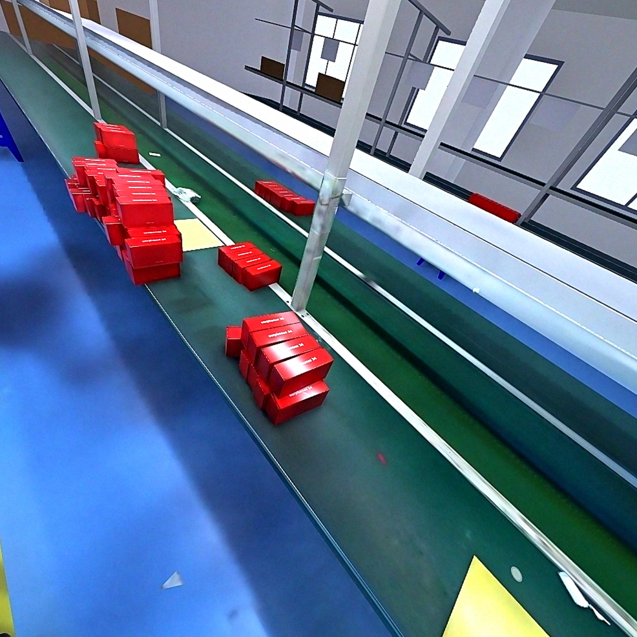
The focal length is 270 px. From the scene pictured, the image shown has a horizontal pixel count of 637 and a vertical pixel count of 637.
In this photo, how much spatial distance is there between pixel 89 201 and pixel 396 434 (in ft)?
3.81

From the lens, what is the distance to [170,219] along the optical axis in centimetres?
75.7

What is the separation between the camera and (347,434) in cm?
58.6

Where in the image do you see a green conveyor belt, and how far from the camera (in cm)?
(434, 383), 78.9 cm

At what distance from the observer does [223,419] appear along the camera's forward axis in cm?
113.4

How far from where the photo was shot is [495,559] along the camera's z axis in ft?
1.59

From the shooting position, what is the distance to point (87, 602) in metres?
0.69

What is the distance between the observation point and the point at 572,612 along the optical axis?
459 mm

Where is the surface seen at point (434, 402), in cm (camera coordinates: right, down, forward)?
(31.1, 22.9, 73.4)

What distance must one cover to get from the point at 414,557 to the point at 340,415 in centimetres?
26.9

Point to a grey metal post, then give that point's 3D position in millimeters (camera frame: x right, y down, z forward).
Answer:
(379, 20), at (99, -487, 456)

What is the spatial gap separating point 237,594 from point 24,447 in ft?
2.76

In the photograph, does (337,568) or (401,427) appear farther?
(337,568)

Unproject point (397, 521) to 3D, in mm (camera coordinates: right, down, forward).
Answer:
(142, 368, 488)

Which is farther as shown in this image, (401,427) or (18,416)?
(18,416)

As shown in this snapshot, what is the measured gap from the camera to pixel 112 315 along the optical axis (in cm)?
136.7

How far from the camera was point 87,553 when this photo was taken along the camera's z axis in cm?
74.7

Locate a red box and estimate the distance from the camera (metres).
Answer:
[256,272], 0.826 metres

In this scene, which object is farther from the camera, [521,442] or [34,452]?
[34,452]

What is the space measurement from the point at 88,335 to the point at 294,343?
1.23 m
